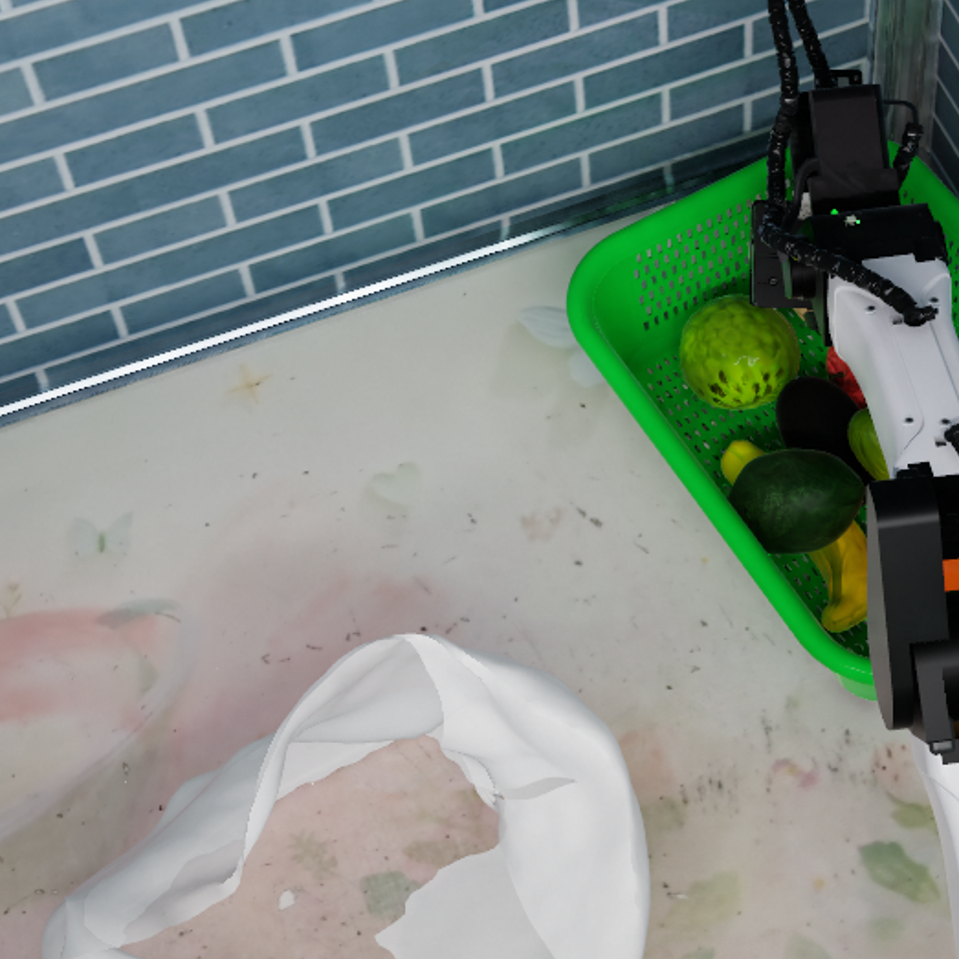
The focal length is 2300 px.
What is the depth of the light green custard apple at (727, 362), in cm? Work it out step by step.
Actual span ≈ 7.6 cm
Edges: (696, 394), (779, 311)
Apparent span = √((779 - 696)² + (394 - 311)²) = 117 px
Depth = focal length × actual span / apparent span = 2300 × 7.6 / 117 = 149.4 cm
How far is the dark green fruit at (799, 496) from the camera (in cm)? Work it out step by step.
Actual span ≈ 6.8 cm
Edges: (766, 453), (833, 542)
Apparent span = √((833 - 766)² + (542 - 453)²) = 111 px
Depth = focal length × actual span / apparent span = 2300 × 6.8 / 111 = 140.9 cm
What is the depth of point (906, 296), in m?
1.167
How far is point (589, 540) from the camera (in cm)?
147.4
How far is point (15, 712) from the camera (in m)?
1.427
